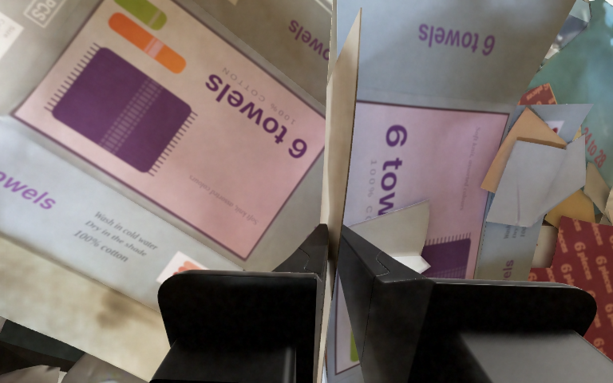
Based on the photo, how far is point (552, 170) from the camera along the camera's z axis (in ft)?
0.721

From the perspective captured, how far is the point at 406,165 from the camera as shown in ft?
0.580

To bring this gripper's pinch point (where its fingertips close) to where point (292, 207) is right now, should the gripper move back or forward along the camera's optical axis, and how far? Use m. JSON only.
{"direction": "forward", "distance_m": 0.131}

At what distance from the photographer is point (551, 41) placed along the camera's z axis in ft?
0.588

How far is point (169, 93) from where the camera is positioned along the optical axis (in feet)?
0.724

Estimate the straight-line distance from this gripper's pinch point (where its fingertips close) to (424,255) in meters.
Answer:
0.156

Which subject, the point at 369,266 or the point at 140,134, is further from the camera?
the point at 140,134

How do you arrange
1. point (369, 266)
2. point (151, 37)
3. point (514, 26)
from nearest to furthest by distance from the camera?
1. point (369, 266)
2. point (514, 26)
3. point (151, 37)

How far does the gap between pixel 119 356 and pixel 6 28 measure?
338 mm

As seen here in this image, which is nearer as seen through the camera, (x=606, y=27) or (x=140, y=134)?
(x=140, y=134)

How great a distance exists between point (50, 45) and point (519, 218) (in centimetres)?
52.0

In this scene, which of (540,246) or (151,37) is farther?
(540,246)

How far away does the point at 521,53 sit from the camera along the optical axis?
17.6 cm

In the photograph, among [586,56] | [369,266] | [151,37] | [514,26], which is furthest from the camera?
[586,56]

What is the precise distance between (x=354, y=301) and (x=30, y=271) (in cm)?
30.5

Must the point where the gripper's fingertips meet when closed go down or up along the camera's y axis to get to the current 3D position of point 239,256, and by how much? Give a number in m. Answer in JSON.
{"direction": "down", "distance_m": 0.053}

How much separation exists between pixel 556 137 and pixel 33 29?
0.532 meters

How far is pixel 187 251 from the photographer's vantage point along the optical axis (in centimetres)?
22.7

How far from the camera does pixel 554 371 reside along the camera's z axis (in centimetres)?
3.0

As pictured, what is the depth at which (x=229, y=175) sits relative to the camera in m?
0.232

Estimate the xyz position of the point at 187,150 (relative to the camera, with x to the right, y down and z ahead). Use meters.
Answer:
(-0.131, -0.045, 0.226)

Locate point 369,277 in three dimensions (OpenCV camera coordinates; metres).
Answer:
(0.019, 0.025, 0.061)

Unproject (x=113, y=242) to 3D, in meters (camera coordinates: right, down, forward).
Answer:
(-0.197, 0.052, 0.209)

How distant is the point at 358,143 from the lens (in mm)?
152

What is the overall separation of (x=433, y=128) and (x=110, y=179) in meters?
0.320

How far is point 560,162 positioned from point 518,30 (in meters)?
0.148

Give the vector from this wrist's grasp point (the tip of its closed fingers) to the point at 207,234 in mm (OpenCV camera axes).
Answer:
(-125, 27, 122)
